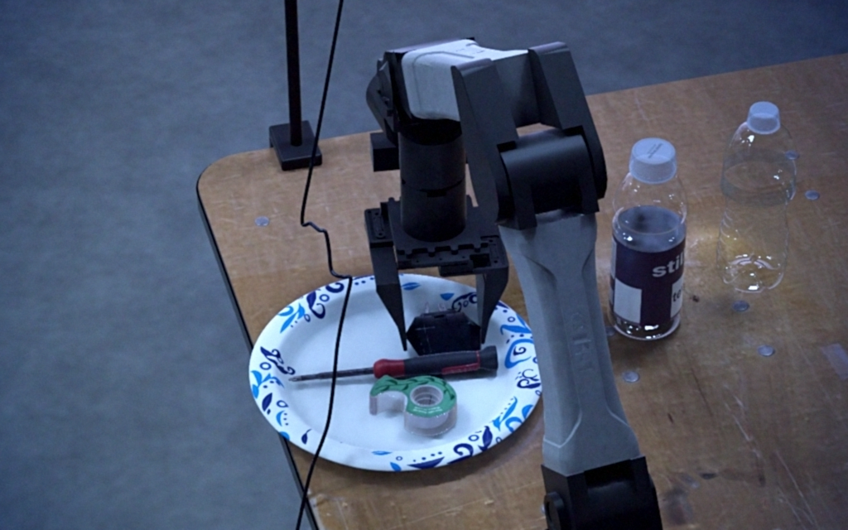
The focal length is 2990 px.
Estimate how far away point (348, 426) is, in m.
2.57
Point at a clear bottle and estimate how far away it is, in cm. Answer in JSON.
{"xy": [659, 211], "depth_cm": 255.7}
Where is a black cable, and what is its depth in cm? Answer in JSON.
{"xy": [327, 243], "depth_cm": 248.7}
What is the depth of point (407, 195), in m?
2.56
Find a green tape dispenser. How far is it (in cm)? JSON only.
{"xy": [416, 394], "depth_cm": 257.0}
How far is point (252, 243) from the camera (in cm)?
275.9
